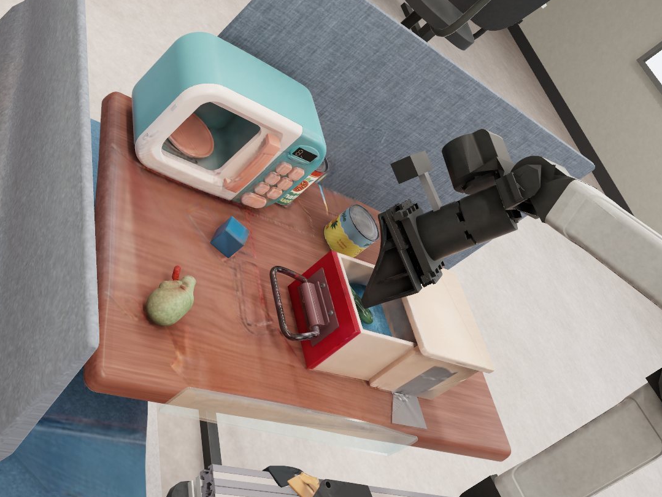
<question>The green toy at 178,294: how wide, in cm? A rough figure will do.</question>
<answer>roughly 4 cm</answer>
<question>Tell me the width of the blue cube block in the real world. Report lengths in cm. A rough figure will do.</question>
<answer>roughly 4 cm</answer>
<question>How far is the blue cube block from me, looking through this camera, in cm? A rough figure will do.</question>
<answer>roughly 90 cm</answer>
<question>How far into the scene is the light wooden box, counting from the camera, in cm? A rough figure will do.</question>
<answer>roughly 92 cm</answer>
